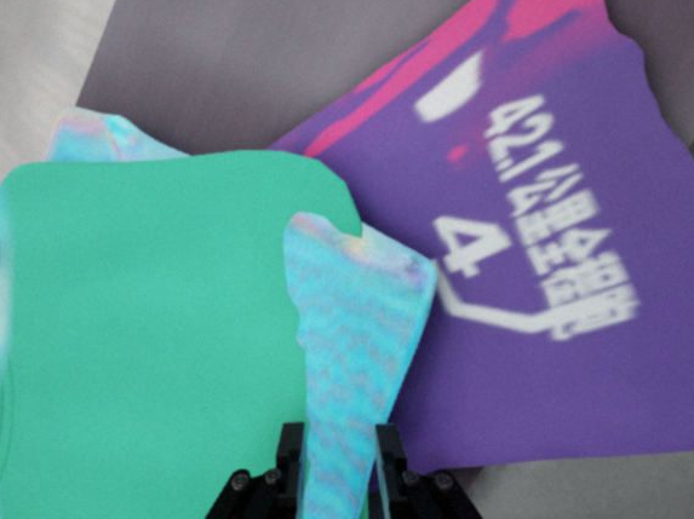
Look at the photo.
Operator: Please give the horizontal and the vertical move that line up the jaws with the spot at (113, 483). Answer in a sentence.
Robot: The planar move that aligns the end effector with the spot at (113, 483) is 128 millimetres left and 75 millimetres down.
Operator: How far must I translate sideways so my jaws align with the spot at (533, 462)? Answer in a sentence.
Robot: I need to move sideways to line up with the spot at (533, 462), and the move is 232 millimetres right.
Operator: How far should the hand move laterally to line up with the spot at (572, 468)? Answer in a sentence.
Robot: The lateral shift required before the jaws line up with the spot at (572, 468) is 266 millimetres right.
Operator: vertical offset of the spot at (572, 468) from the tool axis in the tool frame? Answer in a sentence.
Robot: According to the wrist camera, the spot at (572, 468) sits relative to the claw's center line at 229 millimetres down.
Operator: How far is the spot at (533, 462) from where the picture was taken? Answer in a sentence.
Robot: The spot at (533, 462) has a depth from the camera of 447 millimetres.
